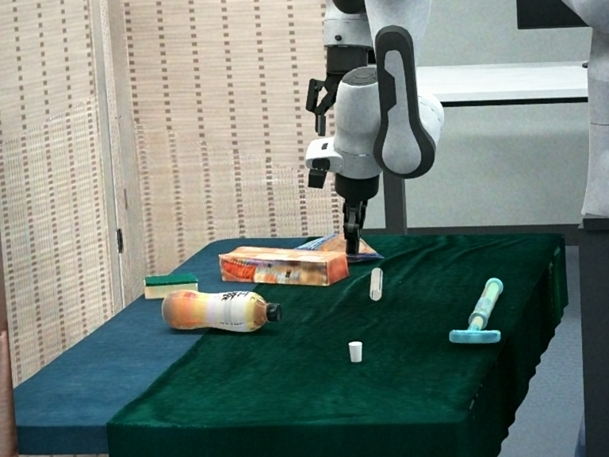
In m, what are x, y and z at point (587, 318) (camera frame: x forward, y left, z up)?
(3.281, -0.428, -0.136)

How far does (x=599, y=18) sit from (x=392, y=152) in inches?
18.97

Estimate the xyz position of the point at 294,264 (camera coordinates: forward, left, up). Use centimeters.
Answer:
(392.1, 1.8, -6.5)

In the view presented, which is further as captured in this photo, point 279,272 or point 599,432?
point 279,272

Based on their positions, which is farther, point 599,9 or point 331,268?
point 331,268

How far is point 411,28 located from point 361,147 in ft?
0.835

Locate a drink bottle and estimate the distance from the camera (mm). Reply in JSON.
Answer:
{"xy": [175, 312], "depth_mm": 3581}

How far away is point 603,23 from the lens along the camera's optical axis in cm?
314.7

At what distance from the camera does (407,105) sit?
345.8cm

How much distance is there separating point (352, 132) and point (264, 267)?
46.6 centimetres

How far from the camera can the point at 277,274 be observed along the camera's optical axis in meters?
3.941

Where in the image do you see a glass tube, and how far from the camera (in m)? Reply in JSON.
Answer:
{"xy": [377, 271], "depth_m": 3.898}

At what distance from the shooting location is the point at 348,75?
357.0cm

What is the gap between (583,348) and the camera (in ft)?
10.799

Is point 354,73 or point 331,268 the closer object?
point 354,73

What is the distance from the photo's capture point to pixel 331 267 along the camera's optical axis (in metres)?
3.912

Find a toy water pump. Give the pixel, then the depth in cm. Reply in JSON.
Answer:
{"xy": [490, 291], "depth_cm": 363.6}

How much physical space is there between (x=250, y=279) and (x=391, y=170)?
554 millimetres

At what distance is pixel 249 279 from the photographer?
3.971 metres

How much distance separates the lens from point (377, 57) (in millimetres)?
3441

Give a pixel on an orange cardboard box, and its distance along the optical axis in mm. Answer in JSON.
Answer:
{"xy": [241, 262], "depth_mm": 3976}
